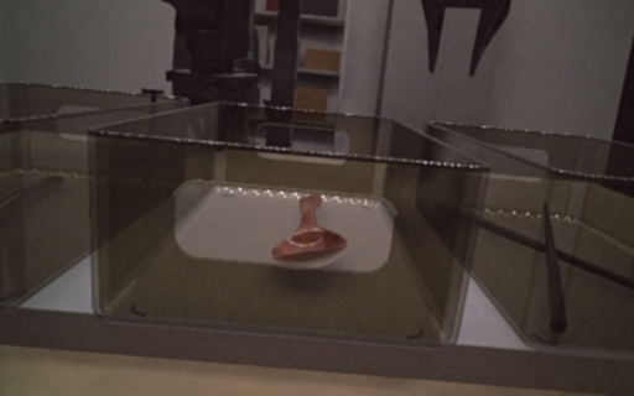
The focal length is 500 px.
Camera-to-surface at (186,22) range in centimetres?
The surface at (186,22) sits about 61.6 centimeters away.
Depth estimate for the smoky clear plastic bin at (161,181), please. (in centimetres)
That's 18.0 centimeters.
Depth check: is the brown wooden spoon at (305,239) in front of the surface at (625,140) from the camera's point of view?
yep
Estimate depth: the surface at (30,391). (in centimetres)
Depth: 18.4 centimeters.
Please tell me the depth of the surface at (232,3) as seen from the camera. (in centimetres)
About 59.1 centimeters from the camera.
